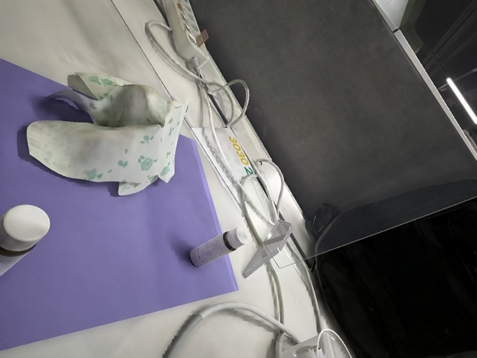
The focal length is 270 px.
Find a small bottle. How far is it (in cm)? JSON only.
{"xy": [195, 256], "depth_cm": 32.5}
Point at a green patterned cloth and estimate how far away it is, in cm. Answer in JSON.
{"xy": [141, 156], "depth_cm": 27.6}
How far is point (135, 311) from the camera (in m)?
0.245
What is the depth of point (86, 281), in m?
0.225
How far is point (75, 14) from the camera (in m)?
0.392
